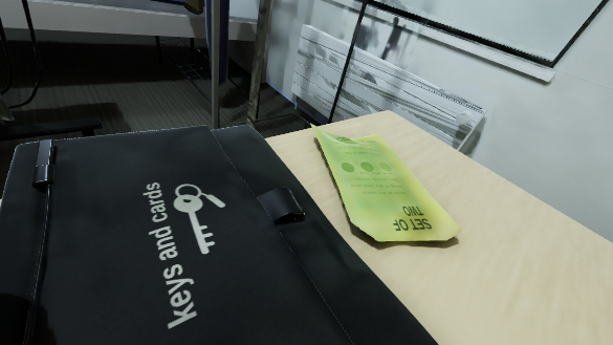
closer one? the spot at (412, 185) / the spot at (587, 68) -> spot at (412, 185)
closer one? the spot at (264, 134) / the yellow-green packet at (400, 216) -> yellow-green packet at (400, 216)
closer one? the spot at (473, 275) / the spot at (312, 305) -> spot at (312, 305)
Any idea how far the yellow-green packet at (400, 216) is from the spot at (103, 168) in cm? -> 13.6
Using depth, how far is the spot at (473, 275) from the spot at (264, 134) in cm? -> 151.1
